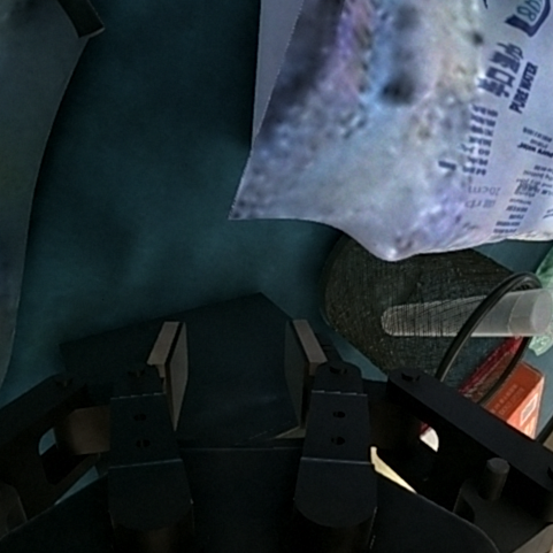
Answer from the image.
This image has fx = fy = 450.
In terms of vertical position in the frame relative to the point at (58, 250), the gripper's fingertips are further down.
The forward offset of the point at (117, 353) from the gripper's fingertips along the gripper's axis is 33 mm.
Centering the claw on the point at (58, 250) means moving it 73 mm to the left and 31 mm up.
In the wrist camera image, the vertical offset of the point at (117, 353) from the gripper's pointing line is 15 mm down.
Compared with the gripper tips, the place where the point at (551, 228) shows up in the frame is higher.
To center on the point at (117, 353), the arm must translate left.
